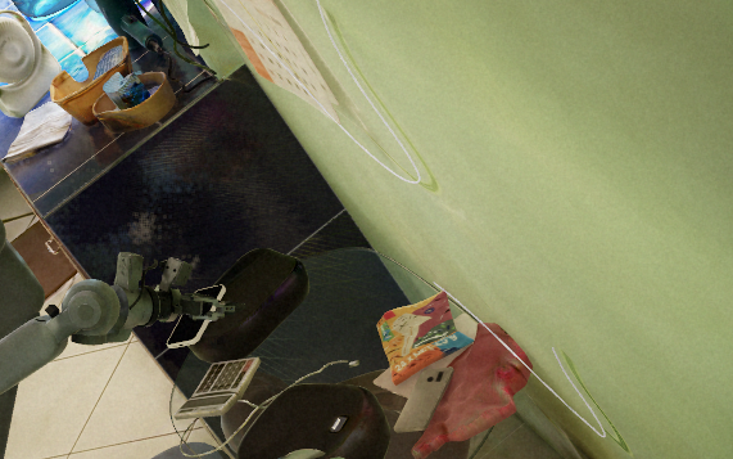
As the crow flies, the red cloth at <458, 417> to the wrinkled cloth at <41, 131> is 1.36 m.
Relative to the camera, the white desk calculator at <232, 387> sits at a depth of 3.68 m.
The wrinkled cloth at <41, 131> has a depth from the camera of 4.10 m.
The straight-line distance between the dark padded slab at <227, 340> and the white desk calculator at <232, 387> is 0.11 m.
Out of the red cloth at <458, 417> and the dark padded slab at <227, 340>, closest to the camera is the red cloth.
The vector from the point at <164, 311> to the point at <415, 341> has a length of 0.53 m.
